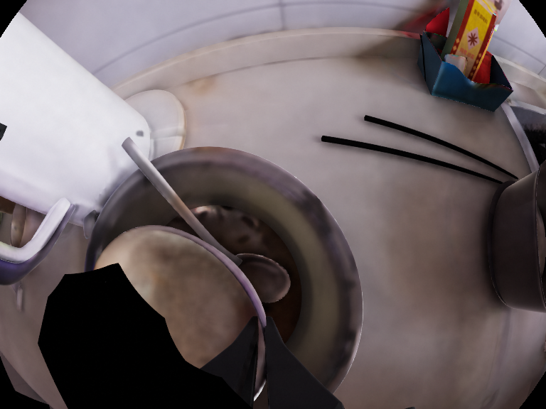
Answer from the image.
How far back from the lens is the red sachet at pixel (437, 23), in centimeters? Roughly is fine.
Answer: 16 cm
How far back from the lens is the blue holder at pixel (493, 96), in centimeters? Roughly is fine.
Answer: 17 cm
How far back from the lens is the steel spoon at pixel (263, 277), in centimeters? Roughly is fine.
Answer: 18 cm
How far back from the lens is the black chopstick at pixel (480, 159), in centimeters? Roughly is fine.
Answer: 18 cm
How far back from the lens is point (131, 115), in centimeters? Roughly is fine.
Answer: 18 cm
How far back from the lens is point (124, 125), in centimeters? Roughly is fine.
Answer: 17 cm
